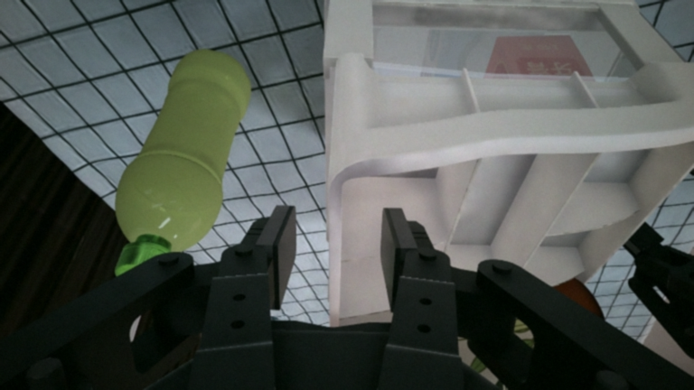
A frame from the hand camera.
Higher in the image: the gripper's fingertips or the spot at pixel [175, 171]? The spot at pixel [175, 171]
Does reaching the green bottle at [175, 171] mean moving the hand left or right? left
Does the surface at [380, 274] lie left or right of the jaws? right
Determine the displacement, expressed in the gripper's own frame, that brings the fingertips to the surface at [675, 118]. Right: 0.117 m, up: 0.043 m, forward: 0.005 m
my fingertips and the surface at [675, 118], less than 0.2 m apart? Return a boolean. True
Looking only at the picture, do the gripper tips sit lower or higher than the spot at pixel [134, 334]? Higher
